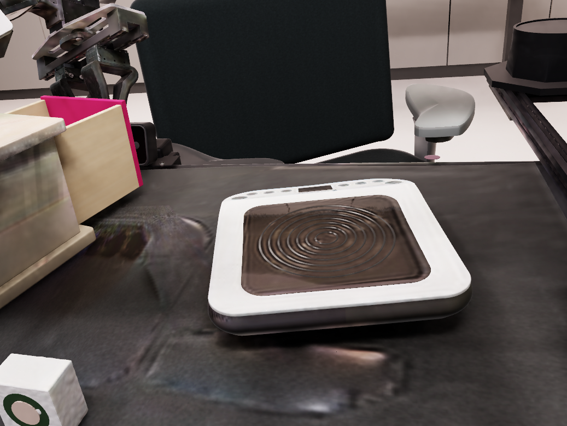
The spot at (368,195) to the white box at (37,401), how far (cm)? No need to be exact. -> 26
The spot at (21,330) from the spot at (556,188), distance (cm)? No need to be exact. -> 45
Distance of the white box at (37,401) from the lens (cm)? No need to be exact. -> 25
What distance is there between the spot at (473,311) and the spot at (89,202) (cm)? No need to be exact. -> 32
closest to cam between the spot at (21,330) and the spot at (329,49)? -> spot at (21,330)
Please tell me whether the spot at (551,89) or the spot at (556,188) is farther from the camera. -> spot at (551,89)
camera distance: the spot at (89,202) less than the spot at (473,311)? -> no
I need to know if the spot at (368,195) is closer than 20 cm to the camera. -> no
